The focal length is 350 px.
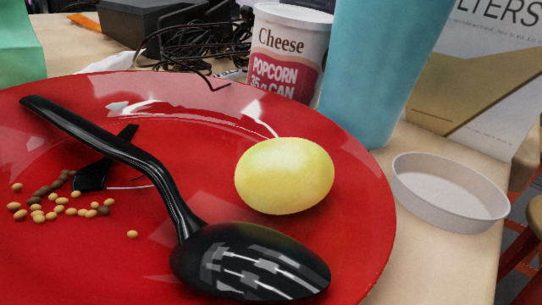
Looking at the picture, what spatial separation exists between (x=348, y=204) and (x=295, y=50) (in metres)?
0.149

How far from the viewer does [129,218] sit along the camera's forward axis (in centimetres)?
18.2

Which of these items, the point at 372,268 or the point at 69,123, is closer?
the point at 372,268

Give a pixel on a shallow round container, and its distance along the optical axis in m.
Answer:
[426,174], 0.275 m

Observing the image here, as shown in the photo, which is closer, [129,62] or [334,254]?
[334,254]

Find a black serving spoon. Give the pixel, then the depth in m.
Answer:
[234, 261], 0.140 m

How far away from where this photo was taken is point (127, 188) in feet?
0.654

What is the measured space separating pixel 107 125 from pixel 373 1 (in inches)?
8.06

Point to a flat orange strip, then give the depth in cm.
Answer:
(87, 24), 47.0 cm

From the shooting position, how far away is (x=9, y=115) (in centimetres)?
22.0

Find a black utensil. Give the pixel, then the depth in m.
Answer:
(94, 180), 0.197 m

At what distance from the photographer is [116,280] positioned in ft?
0.490

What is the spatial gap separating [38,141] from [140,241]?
10.7 cm

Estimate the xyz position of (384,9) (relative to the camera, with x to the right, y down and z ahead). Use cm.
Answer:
(7.5, -9.4, 23.1)

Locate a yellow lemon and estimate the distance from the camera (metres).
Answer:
[295,171], 0.178 metres

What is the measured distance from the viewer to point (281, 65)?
0.301 metres

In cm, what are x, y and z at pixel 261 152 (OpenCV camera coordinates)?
(-0.5, 0.0, 18.2)

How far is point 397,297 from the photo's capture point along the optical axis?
169mm

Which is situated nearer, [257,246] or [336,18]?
[257,246]

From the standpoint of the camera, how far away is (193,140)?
260 millimetres

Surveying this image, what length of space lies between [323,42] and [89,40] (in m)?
0.297

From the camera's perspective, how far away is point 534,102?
29.2 cm
